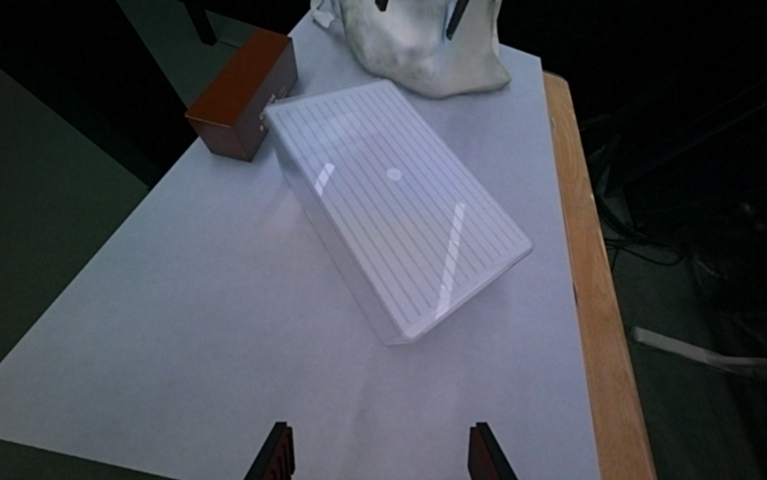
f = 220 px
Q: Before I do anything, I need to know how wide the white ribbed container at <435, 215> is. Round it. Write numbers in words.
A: sixteen centimetres
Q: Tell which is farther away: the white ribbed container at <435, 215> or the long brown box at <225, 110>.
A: the long brown box
